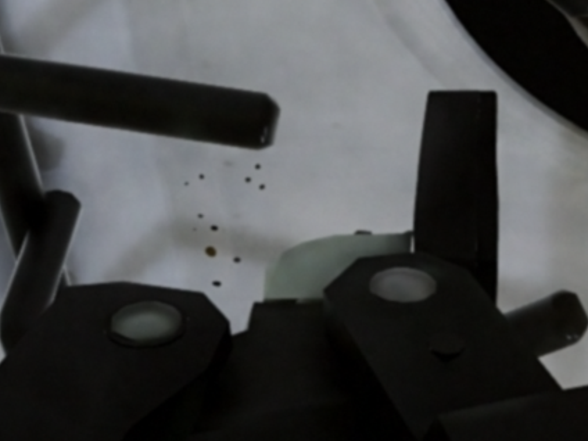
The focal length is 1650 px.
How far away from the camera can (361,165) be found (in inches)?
10.45

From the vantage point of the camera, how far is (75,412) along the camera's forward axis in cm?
10.9

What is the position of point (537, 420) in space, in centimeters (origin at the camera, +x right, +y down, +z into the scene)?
(1.5, 1.2, 10.0)

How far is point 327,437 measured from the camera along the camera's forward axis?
11.9cm

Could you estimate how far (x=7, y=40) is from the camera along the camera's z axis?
0.245m

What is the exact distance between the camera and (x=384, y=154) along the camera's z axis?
26.2cm

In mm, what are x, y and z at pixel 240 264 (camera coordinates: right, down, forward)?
(-9, 8, 295)

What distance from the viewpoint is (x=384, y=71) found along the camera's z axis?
0.248 m

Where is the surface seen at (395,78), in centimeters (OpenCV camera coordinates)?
(1.5, -2.1, 24.8)

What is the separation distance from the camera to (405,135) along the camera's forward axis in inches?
10.11

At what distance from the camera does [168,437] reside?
113mm

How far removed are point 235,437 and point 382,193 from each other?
15.4cm

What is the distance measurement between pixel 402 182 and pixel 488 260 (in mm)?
136

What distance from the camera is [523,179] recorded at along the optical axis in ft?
0.842
